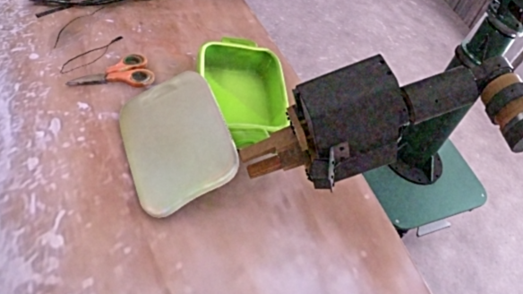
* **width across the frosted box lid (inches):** 4.6
